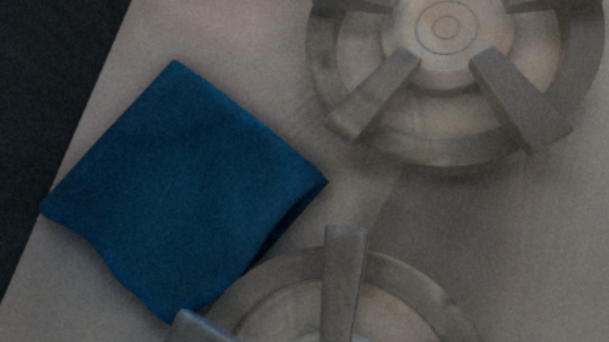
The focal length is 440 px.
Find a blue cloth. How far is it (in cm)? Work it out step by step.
Position in the image: (166, 199)
Endpoints: (112, 273), (253, 115)
Size in pixels = √((253 - 112)² + (273 - 115)²) = 212 px
Real size ≈ 9.9 cm
Depth = focal length × real size / size in pixels = 440 × 9.9 / 212 = 20.5 cm
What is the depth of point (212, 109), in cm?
21.6
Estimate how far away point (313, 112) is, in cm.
21.4
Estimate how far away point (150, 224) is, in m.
0.207
